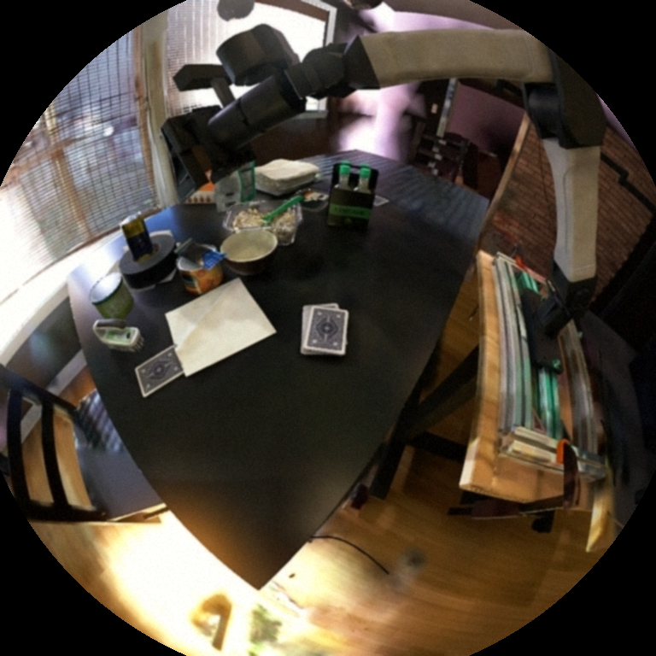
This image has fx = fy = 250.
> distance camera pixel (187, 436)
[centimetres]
27.9 cm
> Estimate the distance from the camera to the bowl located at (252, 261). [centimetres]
41.2 cm
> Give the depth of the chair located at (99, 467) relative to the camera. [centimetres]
40.2 cm
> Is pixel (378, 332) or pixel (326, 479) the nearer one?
pixel (326, 479)
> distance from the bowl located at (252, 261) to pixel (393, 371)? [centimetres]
30.4 cm
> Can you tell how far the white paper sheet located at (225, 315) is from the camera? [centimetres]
40.7 cm
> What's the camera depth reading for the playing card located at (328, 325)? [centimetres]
40.0 cm
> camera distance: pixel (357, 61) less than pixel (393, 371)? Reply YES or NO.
YES
